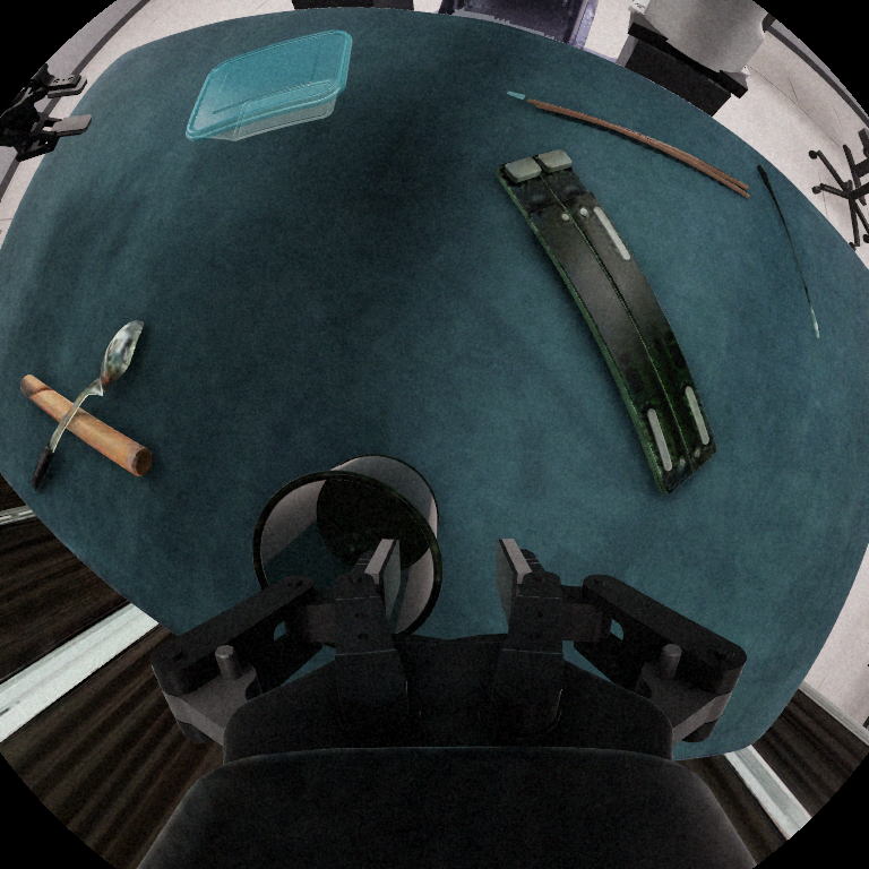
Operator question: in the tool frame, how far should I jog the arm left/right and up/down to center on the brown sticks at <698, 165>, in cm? right 23.9 cm, up 30.0 cm
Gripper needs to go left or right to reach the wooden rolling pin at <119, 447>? left
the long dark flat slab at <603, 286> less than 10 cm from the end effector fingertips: no
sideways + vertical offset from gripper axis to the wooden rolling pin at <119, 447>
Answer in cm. left 26.3 cm, up 3.8 cm
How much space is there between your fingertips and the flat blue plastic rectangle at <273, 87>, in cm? ~35.7 cm
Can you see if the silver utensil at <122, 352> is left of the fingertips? yes
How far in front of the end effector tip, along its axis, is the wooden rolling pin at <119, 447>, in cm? ~7.3 cm
